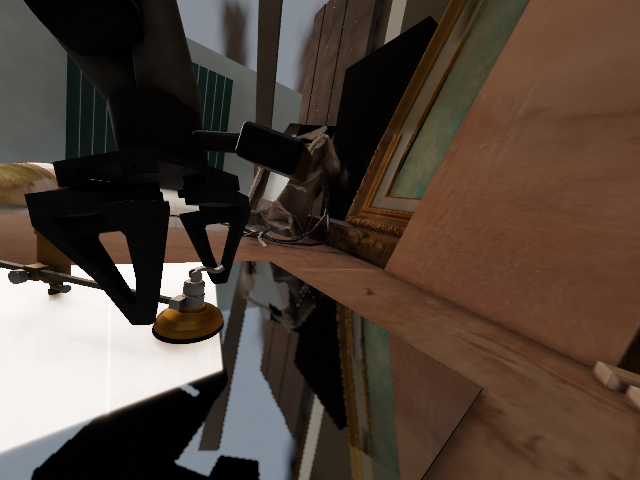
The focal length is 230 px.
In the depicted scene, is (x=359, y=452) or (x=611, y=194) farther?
(x=611, y=194)

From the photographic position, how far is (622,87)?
0.332 metres

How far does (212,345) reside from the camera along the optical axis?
169mm

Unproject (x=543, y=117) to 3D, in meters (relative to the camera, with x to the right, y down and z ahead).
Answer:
(0.392, -0.215, 0.397)

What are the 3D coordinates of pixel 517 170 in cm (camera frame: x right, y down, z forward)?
(34.2, -12.1, 39.2)

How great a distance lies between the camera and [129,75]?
0.493 ft

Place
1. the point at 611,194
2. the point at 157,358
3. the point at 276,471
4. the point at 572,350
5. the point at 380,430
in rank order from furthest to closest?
the point at 611,194, the point at 572,350, the point at 157,358, the point at 380,430, the point at 276,471

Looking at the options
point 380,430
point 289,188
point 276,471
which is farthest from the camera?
point 289,188

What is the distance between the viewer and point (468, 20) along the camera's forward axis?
658mm

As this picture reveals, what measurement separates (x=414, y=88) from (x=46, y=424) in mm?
943

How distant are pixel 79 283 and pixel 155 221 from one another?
12.3 cm

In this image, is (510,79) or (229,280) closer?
(229,280)

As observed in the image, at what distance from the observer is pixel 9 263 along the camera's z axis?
182mm

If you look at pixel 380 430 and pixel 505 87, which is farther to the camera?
pixel 505 87

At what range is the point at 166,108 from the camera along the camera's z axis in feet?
0.488

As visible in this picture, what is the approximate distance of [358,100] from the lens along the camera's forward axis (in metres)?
1.011

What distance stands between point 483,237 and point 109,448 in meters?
0.480

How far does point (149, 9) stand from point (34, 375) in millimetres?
211

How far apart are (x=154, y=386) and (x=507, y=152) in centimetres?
58.2

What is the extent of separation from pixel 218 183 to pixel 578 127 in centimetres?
52.8

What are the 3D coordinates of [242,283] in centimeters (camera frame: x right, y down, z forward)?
(-10.2, 5.7, 29.7)

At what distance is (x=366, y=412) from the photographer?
0.444 ft

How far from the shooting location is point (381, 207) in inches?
26.08
